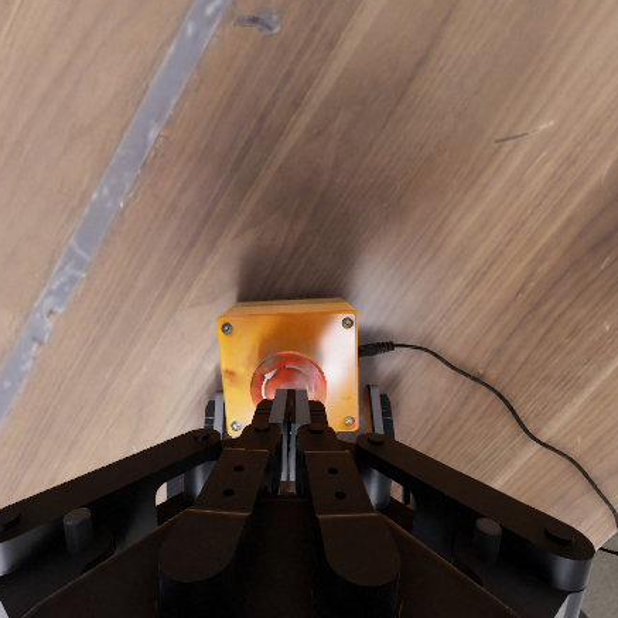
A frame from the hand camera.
How far are the spot at [187, 170] and the spot at [106, 41] from each other (centimeters)? Just the number. 8.3
How far are the spot at [30, 465] and the spot at [523, 235] from each other (centimeters)? Just the number. 40.3
How far are the spot at [313, 539] and the spot at [24, 24] from each other (centimeters)? Just the number. 31.8
